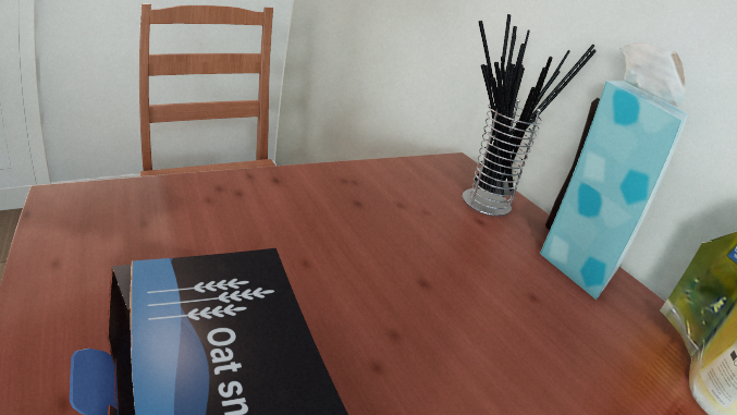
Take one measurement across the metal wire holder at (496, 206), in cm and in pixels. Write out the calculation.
True size: about 19.1 cm
Opposite edges: (481, 213), (519, 99)
Size in pixels = sqrt((519 - 481)^2 + (213 - 99)^2) = 120 px
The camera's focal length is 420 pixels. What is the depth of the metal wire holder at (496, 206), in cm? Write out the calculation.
Distance from the camera = focal length * true size / size in pixels = 420 * 19.1 / 120 = 66.9 cm
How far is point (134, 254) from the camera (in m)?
0.397
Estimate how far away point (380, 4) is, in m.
1.119
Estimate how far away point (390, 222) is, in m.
0.574
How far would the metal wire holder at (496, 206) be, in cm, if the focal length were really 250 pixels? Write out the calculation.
Distance from the camera = focal length * true size / size in pixels = 250 * 19.1 / 120 = 39.8 cm
